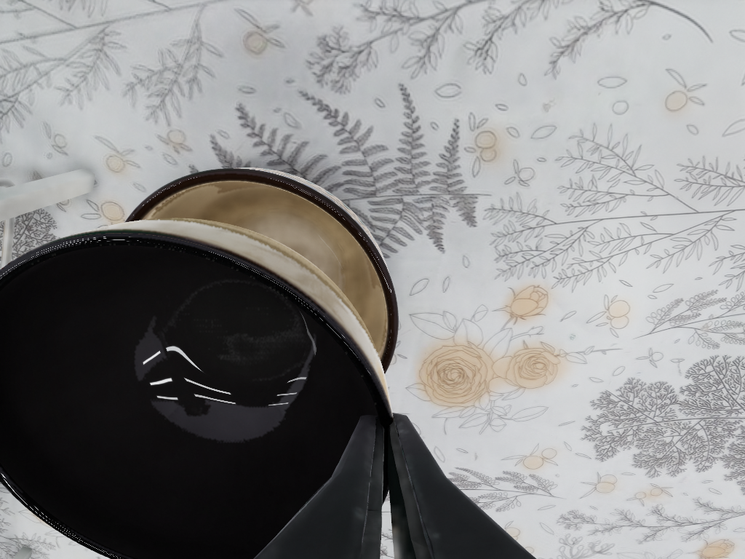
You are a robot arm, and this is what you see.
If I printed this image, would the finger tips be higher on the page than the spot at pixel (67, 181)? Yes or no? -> No.
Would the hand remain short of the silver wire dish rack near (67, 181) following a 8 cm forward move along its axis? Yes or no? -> Yes.
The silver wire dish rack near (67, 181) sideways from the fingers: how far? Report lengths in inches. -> 5.4 in left.
